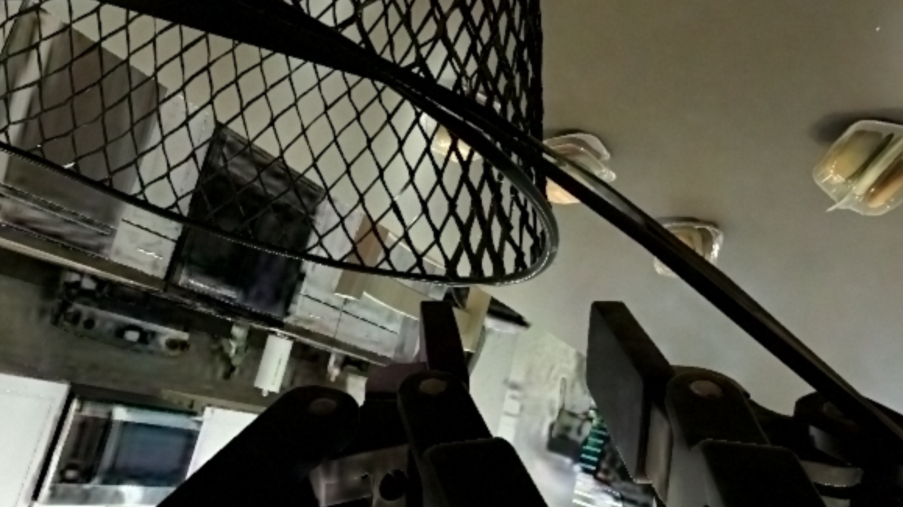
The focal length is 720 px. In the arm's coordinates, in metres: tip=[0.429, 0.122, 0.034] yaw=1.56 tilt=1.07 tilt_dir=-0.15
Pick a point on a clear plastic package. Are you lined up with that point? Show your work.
Clear plastic package: at (861, 167)
Going straight down, the gripper lands at: (531, 275)
Offset right in the image ≈ 0.123 m
Offset up in the image ≈ -0.089 m, after correcting for the viewing angle (in raw pixels, the point is above the landing spot)
Image right, in the arm's axes = (cos(yaw), sin(yaw)) = (cos(1.56), sin(1.56)) = (0.011, 1.000)
Image up, in the arm's axes = (-sin(yaw), cos(yaw)) = (-1.000, 0.011)
Move = offset right × image right + offset up × image up = 0.123 × (0.011, 1.000) + (-0.089) × (-1.000, 0.011) = (0.090, 0.122) m
Goal = tip + move = (0.429, 0.122) + (0.090, 0.122) = (0.519, 0.244) m
Distance to move = √(0.090² + 0.122²) = 0.152 m
Lined up (within 0.02 m)? 0.152 ≥ 0.02, so no
